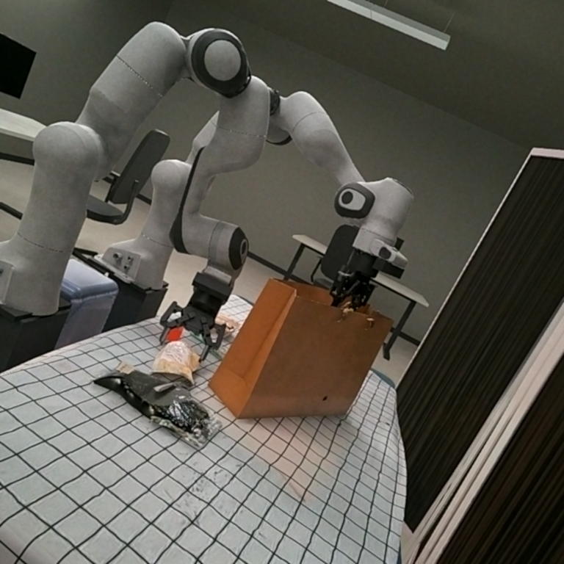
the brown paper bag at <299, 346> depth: 38.7 in
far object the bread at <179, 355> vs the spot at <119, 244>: the spot at <119, 244>
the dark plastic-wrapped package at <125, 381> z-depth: 33.1 in
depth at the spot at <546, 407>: 43.7 in
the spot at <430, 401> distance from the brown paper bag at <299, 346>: 47.2 in
